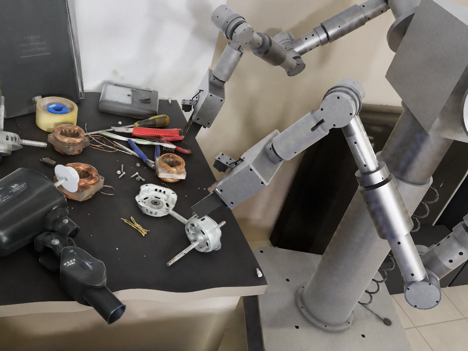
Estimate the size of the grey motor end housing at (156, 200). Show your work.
Physical size ≈ 8.5 cm
Opposite edges: (136, 194), (174, 206)
Apparent size = √((174 - 136)² + (206 - 194)²) = 40 px
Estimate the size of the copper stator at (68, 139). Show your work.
Physical size ≈ 8.0 cm
Opposite edges: (57, 126), (80, 152)
Apparent size = √((80 - 57)² + (152 - 126)²) = 35 px
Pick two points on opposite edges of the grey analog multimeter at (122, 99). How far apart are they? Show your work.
Physical size ≈ 15.9 cm
Opposite edges: (101, 95), (158, 106)
Apparent size = √((158 - 101)² + (106 - 95)²) = 58 px
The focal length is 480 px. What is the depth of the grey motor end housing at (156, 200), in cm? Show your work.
Depth = focal length · physical size / apparent size = 480 · 8.5 / 40 = 102.0 cm
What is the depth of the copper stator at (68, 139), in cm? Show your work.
Depth = focal length · physical size / apparent size = 480 · 8.0 / 35 = 109.7 cm
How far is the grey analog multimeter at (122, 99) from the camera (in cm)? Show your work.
Depth = focal length · physical size / apparent size = 480 · 15.9 / 58 = 131.6 cm
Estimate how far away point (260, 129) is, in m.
1.786
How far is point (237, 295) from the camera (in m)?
0.964
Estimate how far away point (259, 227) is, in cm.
213.1
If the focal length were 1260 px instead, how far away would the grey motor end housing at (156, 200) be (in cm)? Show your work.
Depth = focal length · physical size / apparent size = 1260 · 8.5 / 40 = 267.8 cm
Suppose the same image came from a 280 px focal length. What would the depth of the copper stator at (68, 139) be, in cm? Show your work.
Depth = focal length · physical size / apparent size = 280 · 8.0 / 35 = 64.0 cm
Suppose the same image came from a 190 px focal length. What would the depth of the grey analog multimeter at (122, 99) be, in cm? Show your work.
Depth = focal length · physical size / apparent size = 190 · 15.9 / 58 = 52.1 cm
